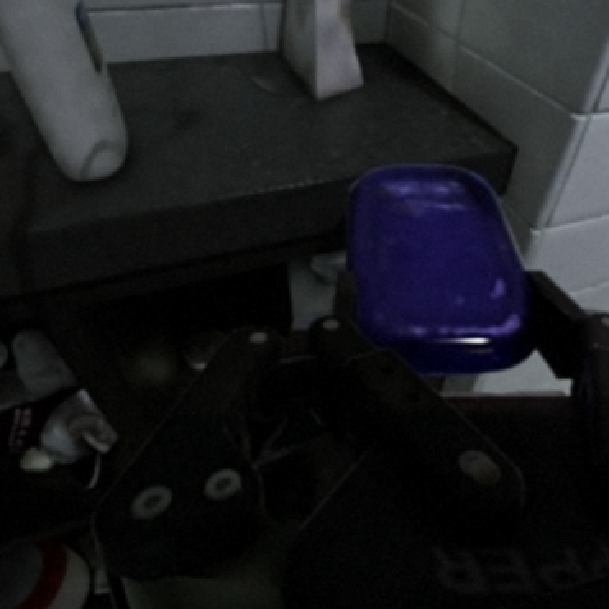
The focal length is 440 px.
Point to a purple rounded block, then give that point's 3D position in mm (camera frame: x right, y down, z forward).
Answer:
[480,297], at (63, -5, 143)

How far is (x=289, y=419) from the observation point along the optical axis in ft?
1.51

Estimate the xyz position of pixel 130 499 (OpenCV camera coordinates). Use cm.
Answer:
(-2.4, 2.7, 7.6)

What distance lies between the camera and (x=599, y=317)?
0.11 m

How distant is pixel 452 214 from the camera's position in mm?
171

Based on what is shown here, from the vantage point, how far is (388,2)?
34.3 cm

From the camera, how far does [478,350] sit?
0.13 metres

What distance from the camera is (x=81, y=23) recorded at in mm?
195

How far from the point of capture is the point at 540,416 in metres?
0.09

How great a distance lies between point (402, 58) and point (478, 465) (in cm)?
36.5

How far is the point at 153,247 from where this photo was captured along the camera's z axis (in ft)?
0.76

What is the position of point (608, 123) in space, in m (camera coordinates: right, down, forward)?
(0.161, -0.096, 0.194)

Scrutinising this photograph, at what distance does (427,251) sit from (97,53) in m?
0.19
